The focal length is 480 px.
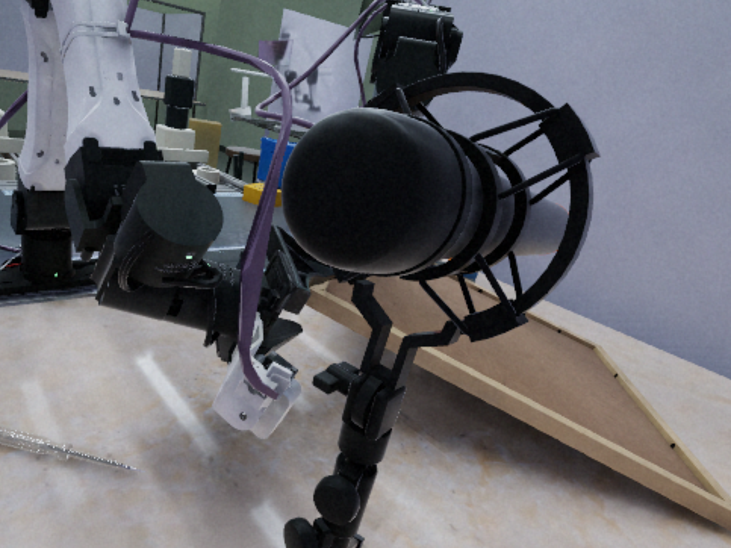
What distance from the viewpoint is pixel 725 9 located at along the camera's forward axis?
0.907 metres

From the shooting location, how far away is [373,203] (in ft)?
0.386

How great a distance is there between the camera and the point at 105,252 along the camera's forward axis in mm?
303

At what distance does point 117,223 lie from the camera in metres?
0.320

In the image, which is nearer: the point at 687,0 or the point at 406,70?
the point at 406,70

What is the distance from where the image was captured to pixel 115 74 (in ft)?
1.117

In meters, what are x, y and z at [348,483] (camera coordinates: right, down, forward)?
(-0.012, 0.085, 0.197)

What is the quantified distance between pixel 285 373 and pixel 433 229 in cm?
18.6

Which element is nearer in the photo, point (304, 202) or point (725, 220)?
point (304, 202)

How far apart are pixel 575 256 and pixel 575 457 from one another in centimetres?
45.5

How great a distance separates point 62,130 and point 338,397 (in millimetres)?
421

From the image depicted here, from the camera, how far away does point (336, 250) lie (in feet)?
0.410

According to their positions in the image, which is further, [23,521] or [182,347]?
[182,347]

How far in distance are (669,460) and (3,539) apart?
1.976 feet

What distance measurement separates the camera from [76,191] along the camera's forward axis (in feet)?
1.041

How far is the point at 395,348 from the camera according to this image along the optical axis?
0.471m

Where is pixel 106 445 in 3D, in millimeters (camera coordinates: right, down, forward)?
(-224, 145, 360)
